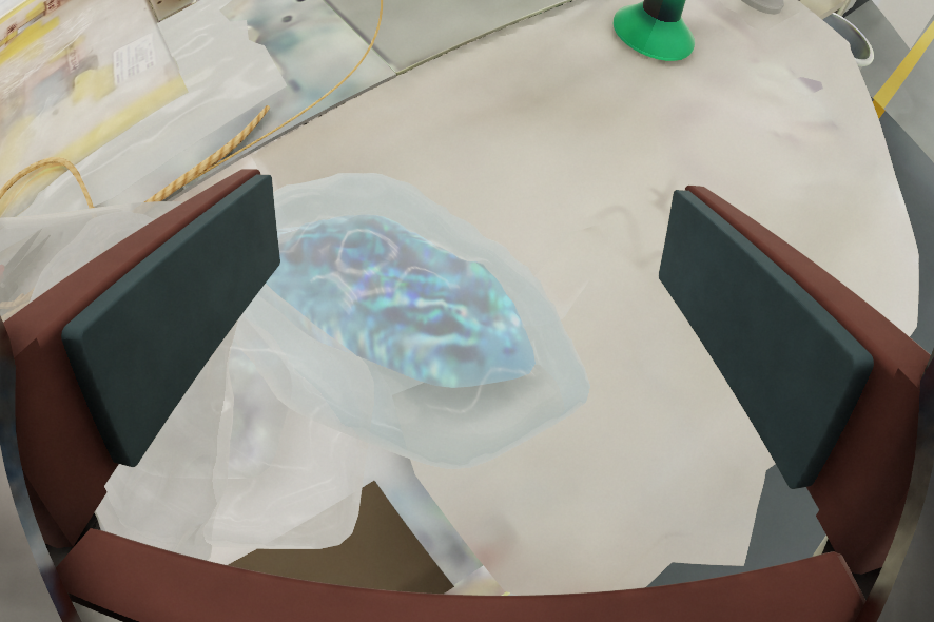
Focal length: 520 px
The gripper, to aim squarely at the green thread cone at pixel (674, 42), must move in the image up.
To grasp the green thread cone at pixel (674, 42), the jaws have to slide right.
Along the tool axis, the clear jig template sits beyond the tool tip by 0.26 m.
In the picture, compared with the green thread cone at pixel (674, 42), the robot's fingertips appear lower.
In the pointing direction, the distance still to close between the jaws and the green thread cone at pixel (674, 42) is 0.28 m.
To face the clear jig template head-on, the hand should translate 0.31 m left and 0.04 m up.
